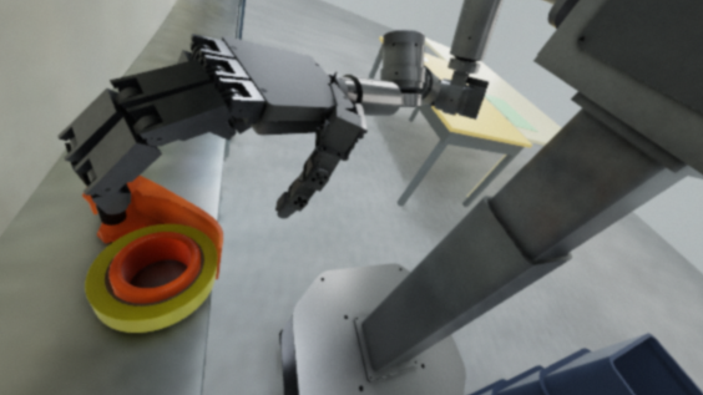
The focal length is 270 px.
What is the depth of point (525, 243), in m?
0.433
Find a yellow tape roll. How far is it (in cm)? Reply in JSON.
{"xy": [99, 300], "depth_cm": 24.3}
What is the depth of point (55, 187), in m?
0.327
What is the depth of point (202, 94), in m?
0.195
